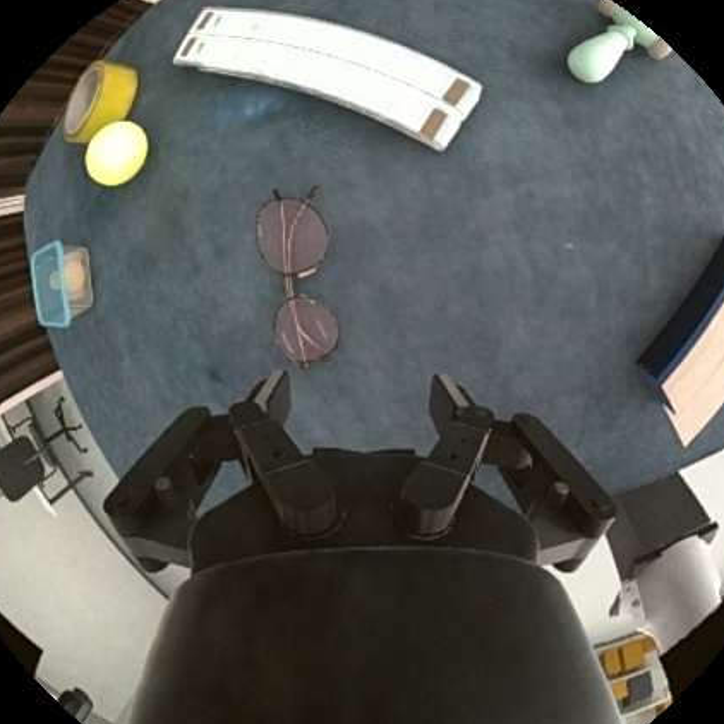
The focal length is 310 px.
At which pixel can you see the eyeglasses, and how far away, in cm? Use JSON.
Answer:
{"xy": [299, 244], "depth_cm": 21.6}

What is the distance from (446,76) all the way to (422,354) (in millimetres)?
216

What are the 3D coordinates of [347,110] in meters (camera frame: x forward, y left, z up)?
(0.186, 0.012, 0.197)

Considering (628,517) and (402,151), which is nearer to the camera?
(402,151)

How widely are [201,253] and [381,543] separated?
297 millimetres

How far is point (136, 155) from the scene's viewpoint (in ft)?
0.685

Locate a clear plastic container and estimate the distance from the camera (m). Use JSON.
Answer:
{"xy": [79, 289], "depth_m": 0.301}

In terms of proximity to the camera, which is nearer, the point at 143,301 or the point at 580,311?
the point at 580,311

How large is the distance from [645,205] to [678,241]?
0.147ft

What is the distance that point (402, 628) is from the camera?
0.063ft

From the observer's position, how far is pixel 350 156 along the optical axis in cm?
20.1

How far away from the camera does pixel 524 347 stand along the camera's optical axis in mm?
218

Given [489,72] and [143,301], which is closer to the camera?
[489,72]

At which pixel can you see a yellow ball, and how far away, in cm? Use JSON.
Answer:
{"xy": [112, 156], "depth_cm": 18.7}

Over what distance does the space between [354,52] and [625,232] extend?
0.803 feet

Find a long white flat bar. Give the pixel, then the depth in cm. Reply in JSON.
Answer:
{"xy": [429, 105], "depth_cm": 15.6}

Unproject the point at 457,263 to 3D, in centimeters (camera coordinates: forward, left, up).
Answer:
(21.1, -6.9, 7.2)

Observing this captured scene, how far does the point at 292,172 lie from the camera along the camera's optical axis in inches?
8.47

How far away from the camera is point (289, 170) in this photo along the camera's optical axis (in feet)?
0.706

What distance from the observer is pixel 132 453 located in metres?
0.436

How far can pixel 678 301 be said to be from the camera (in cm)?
16.1
